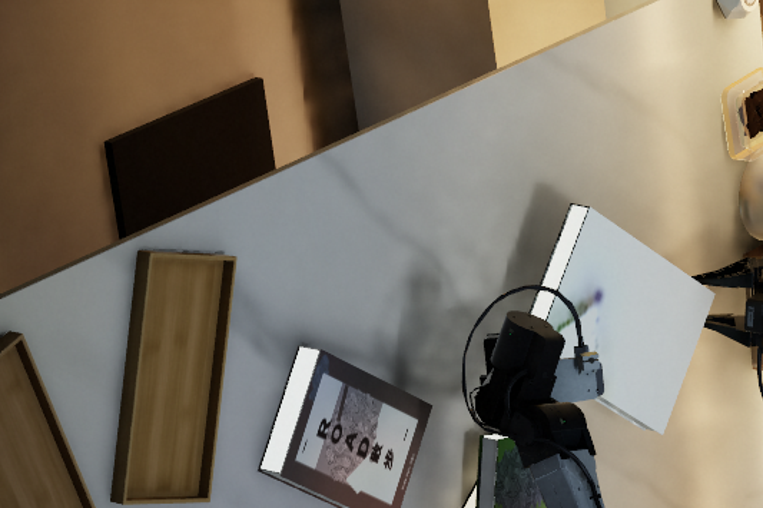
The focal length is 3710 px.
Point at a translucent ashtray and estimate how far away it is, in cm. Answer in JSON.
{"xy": [757, 129], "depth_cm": 478.9}
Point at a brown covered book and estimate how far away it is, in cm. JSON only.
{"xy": [335, 424], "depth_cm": 421.2}
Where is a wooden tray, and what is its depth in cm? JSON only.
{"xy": [158, 374], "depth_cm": 402.7}
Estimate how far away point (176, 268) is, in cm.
402.9
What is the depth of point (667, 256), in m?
4.718
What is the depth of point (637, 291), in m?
4.504
